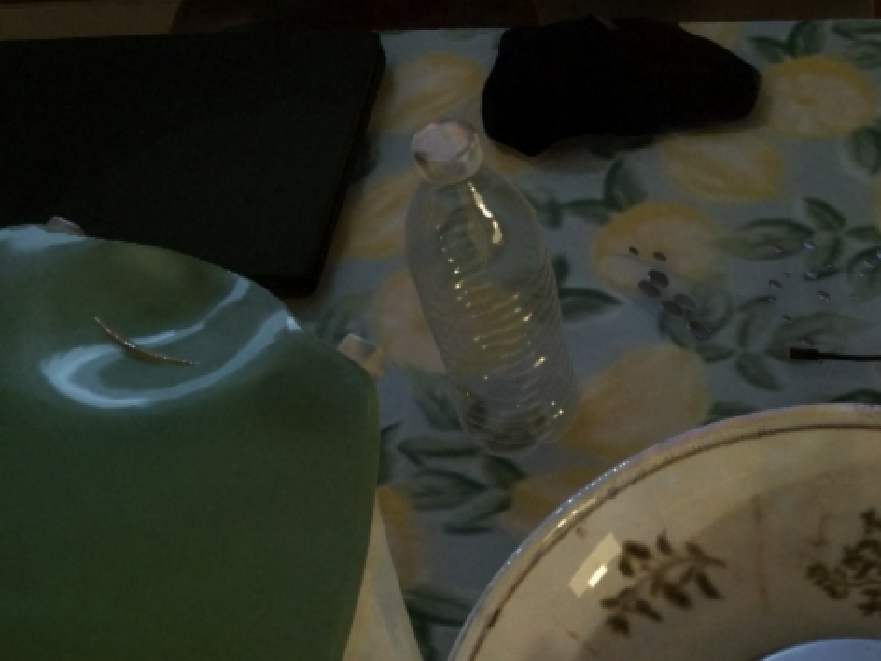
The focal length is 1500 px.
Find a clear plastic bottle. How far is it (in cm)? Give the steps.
Position in the image: (508, 353)
Edge pixels: (429, 328), (557, 289)
Span in pixels = √((557 - 429)² + (328 - 289)²) = 134 px
Physical span ≈ 6.2 cm
Depth = focal length · physical span / span in pixels = 1500 · 6.2 / 134 = 69.4 cm
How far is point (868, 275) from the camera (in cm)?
81.8
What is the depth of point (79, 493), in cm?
46.8
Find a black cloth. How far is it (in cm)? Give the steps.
Position in the image: (590, 86)
Edge pixels: (481, 99), (737, 56)
Span in pixels = √((737 - 481)² + (99 - 56)²) = 260 px
Physical span ≈ 15.8 cm
Depth = focal length · physical span / span in pixels = 1500 · 15.8 / 260 = 91.2 cm
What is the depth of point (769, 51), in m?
0.950
